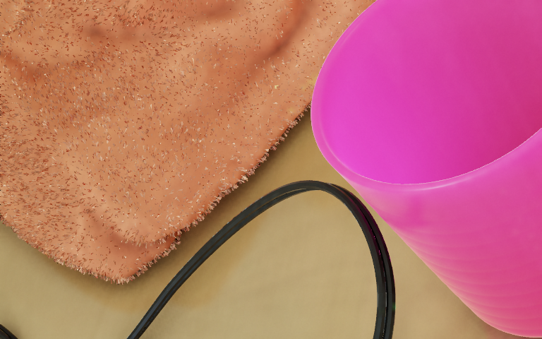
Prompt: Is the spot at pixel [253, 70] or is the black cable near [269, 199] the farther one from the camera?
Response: the spot at pixel [253, 70]

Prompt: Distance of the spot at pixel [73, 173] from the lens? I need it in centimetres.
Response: around 56.4 cm

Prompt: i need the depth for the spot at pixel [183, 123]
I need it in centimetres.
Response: around 56.9 cm

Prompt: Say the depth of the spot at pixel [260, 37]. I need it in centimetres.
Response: around 57.7 cm

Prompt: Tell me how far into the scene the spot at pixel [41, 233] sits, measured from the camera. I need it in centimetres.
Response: around 57.7 cm

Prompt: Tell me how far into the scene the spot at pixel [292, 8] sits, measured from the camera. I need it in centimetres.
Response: around 57.7 cm

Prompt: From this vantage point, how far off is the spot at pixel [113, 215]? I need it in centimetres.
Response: around 55.4 cm

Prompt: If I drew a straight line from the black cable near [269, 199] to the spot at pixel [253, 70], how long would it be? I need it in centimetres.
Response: around 9.2 cm

